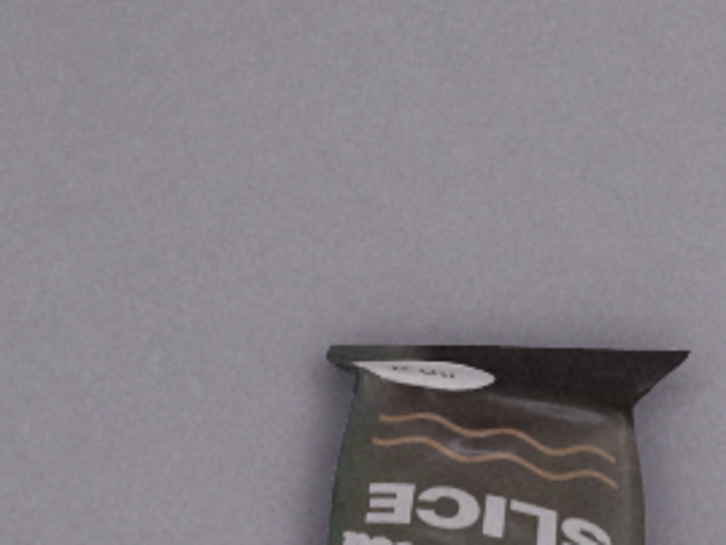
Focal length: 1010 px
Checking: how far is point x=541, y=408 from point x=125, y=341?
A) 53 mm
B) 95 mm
B)

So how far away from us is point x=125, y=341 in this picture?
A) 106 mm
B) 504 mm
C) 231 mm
C)

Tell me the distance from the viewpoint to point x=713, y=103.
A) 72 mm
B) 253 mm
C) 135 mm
B)

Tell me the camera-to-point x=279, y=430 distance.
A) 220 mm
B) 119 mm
A)

